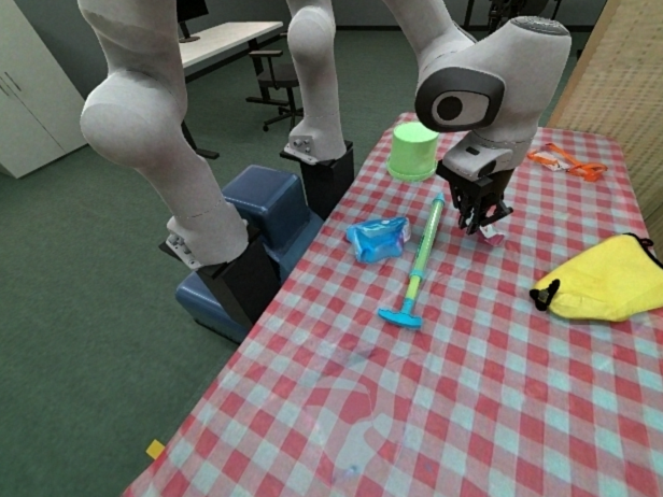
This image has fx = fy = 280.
**Question:** Which one is more in the foreground, the orange neck ribbon @ (590, 175) or the yellow cloth @ (600, 274)?
**Answer:** yellow cloth

**Question:** Which one is more in the foreground, the surface at (512, 119) or the blue pack @ (375, 247)?
**Answer:** surface at (512, 119)

**Question:** Which one is more in the foreground, the water pump @ (404, 316) or the green bucket @ (418, 167)?
**Answer:** water pump

**Question:** Which one is more in the foreground, the surface at (101, 113) or the surface at (257, 188)?
**Answer:** surface at (101, 113)

